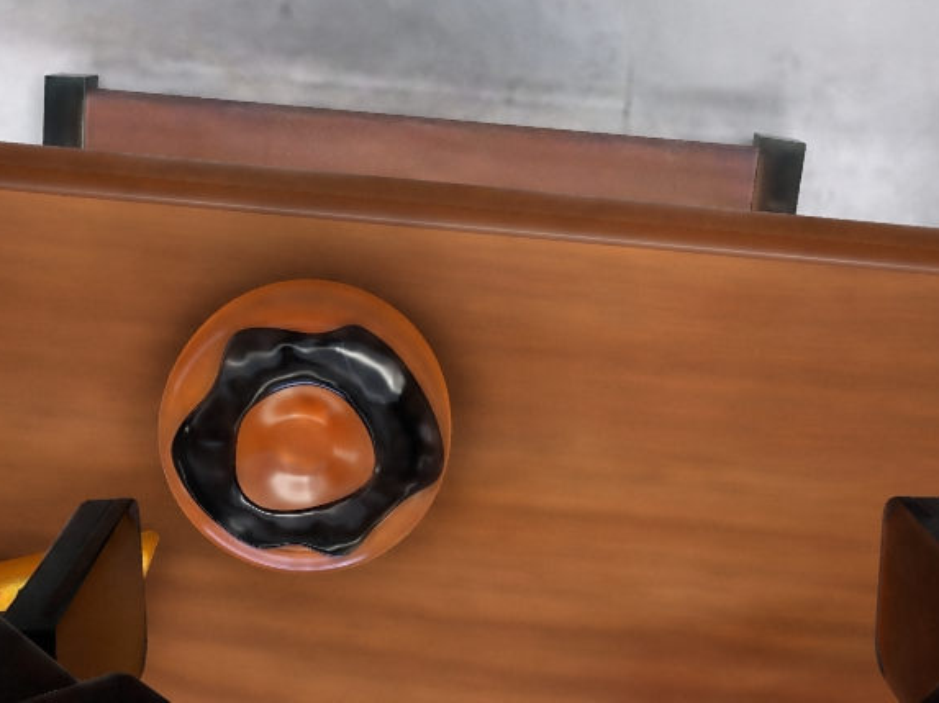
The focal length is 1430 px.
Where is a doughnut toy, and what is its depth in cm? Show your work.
Pixel: (285, 464)
Opposite edges: (304, 280), (304, 573)
Size in pixels = 573 − 280 = 293 px
Physical size ≈ 6.0 cm
Depth = focal length × physical size ÷ size in pixels = 1430 × 6.0 ÷ 293 = 29.3 cm
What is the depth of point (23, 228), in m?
0.301
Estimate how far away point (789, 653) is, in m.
0.327
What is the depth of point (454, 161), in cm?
100.1
